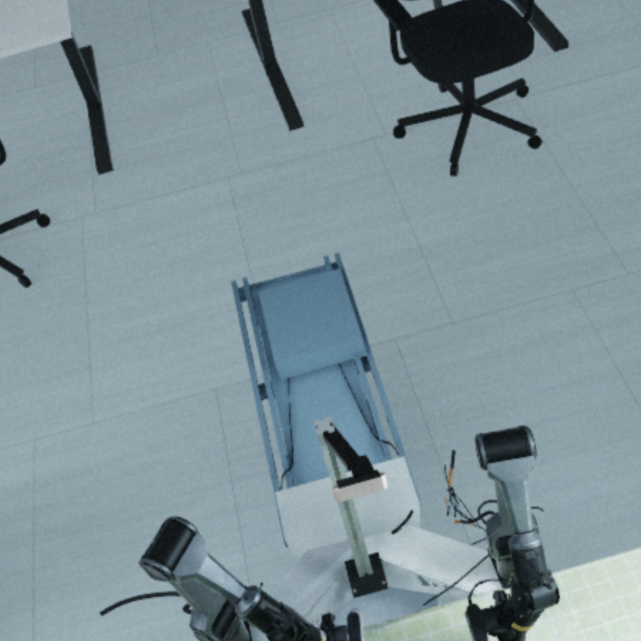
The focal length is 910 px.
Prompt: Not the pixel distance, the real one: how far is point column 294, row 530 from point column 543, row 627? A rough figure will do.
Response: about 0.6 m

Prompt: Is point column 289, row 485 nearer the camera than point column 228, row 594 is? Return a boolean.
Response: false

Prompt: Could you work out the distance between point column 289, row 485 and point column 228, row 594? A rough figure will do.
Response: about 0.6 m

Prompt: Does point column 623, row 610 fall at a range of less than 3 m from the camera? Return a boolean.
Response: true

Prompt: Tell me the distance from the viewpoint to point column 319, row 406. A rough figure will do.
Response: about 2.3 m

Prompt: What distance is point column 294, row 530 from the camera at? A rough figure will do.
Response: about 2.0 m

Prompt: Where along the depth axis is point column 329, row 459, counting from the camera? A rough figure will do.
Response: about 1.6 m

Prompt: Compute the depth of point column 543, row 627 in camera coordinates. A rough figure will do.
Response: about 1.8 m

